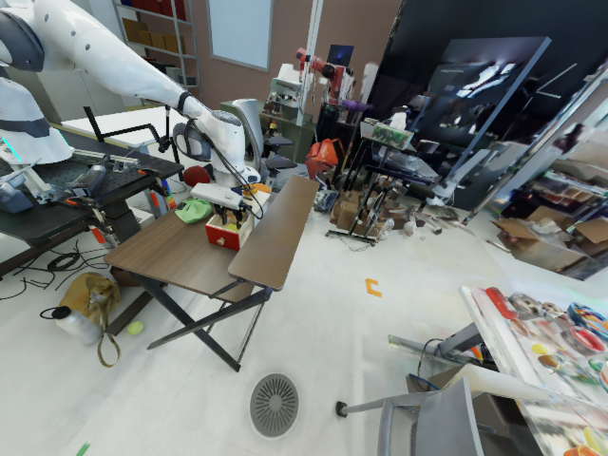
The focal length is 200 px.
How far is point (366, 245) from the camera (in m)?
1.952
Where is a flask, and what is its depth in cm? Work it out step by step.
Position in the image: (85, 331)
Edge pixels: (50, 308), (98, 338)
Size in pixels = sqrt((98 - 50)^2 + (338 - 308)^2) = 57 px
Actual size ≈ 27.2 cm
Distance from the camera = focal length * actual size / size in pixels = 200 * 27.2 / 57 = 95.4 cm
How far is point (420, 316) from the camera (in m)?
1.454
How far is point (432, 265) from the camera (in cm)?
192.0
